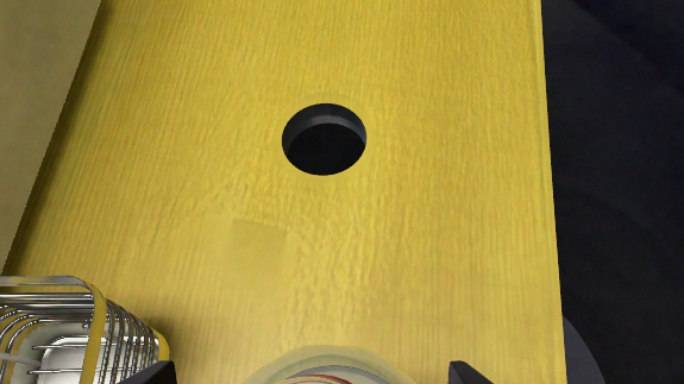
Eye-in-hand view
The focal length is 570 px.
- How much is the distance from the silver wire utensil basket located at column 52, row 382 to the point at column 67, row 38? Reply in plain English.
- I'd say 8.4 inches.
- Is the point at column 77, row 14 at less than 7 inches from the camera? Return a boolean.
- False
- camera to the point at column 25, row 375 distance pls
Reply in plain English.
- Looks like 12.1 inches.
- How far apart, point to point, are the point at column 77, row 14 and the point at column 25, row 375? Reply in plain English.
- The distance is about 9.1 inches.
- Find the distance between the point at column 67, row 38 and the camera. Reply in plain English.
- About 14.8 inches.
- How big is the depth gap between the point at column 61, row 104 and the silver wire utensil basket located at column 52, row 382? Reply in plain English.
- by 2.4 inches
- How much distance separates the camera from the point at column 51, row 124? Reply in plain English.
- 14.4 inches or so.
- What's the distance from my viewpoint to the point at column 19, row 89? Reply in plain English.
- Somewhere near 13.1 inches.
